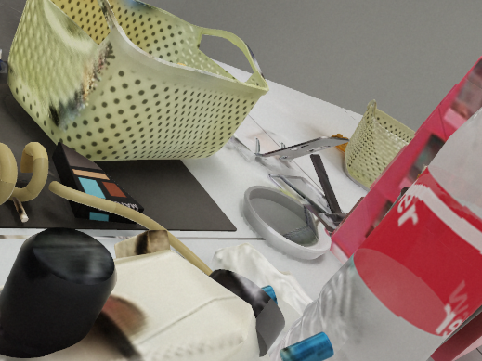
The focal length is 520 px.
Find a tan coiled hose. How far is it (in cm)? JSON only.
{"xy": [6, 188], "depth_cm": 24.6}
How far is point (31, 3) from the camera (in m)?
0.319
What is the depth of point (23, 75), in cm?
32.8
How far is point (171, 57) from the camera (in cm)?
45.8
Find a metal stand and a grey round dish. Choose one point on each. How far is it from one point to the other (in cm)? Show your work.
Metal stand: pixel (290, 155), depth ≈ 54.2 cm
Grey round dish: pixel (279, 215), depth ≈ 43.8 cm
Difference across the image ≈ 6.6 cm
Depth difference = 54.2 − 43.8 = 10.4 cm
Total distance = √(difference across the image² + depth difference²) = √(6.6² + 10.4²) = 12.3 cm
